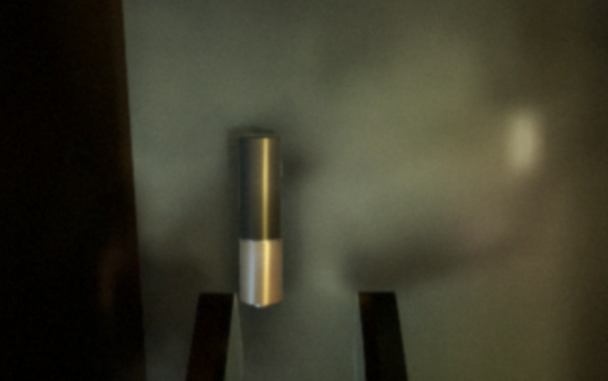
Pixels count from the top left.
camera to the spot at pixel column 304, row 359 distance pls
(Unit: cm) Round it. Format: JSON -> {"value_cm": 18}
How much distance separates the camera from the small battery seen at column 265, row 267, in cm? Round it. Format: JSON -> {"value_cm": 17}
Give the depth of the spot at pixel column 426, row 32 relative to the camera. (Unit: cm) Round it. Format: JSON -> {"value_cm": 16}
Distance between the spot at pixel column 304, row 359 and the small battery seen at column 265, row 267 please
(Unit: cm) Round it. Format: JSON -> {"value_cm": 3}
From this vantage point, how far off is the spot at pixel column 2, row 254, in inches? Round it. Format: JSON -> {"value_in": 5}
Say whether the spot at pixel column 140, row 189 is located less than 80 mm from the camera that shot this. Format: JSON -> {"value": false}
